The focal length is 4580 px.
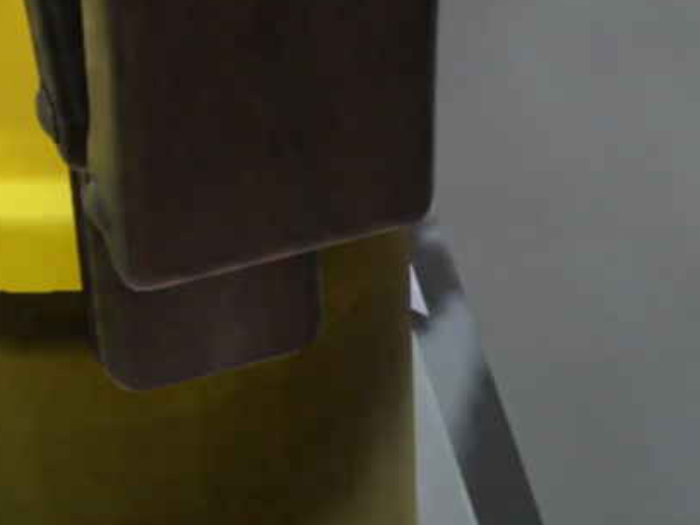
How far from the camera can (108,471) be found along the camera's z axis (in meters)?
0.46

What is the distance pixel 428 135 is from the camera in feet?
1.25

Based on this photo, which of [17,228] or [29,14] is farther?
[17,228]

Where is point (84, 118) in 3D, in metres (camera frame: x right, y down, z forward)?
(-0.023, -0.013, 0.401)

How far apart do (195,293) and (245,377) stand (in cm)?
2.3

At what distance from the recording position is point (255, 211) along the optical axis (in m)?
0.38

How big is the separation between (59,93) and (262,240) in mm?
26

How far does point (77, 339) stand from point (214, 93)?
0.08 meters

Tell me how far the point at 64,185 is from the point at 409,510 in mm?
90

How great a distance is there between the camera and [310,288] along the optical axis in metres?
0.44

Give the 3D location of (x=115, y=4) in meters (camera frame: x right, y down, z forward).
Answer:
(-0.018, -0.020, 0.356)

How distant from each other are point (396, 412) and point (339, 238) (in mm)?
97

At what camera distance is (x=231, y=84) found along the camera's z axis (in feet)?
1.21

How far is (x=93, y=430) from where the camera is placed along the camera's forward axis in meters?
0.45

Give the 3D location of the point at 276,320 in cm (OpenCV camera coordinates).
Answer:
(-0.7, 0.6, 43.9)

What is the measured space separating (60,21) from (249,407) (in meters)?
0.07

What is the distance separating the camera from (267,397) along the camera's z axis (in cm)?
45.7

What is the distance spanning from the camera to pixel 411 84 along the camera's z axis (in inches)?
14.77

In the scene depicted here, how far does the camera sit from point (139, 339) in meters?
0.43
